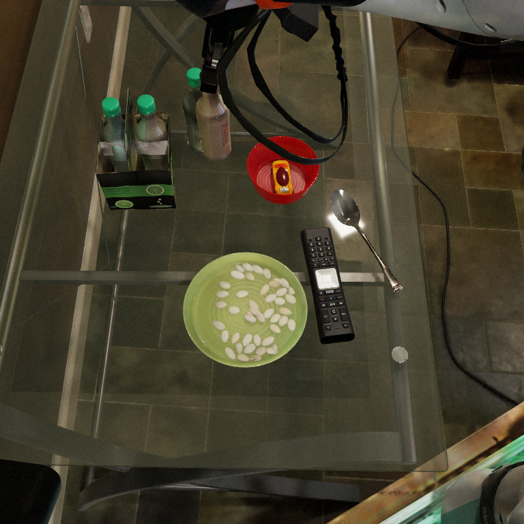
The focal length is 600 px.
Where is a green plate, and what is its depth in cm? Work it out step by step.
Pixel: (197, 329)
Edges: (182, 309), (307, 309)
Size in the image = 307 − 182 = 125 px
Physical size ≈ 18.7 cm
Depth = focal length × physical size / size in the image = 600 × 18.7 / 125 = 89.8 cm
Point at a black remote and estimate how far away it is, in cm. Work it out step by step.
Pixel: (316, 241)
Edges: (311, 288), (341, 282)
Size in the image = √((341 − 311)² + (288 − 282)²) = 31 px
Physical size ≈ 4.7 cm
Depth = focal length × physical size / size in the image = 600 × 4.7 / 31 = 91.0 cm
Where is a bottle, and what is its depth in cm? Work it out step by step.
Pixel: (153, 132)
Edges: (136, 126), (166, 126)
Size in the image = 166 − 136 = 30 px
Physical size ≈ 4.6 cm
Depth = focal length × physical size / size in the image = 600 × 4.6 / 30 = 92.0 cm
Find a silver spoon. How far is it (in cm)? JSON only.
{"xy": [345, 210], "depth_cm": 100.0}
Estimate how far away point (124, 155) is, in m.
0.954
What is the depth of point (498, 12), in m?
0.335
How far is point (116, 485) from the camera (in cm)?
115.2
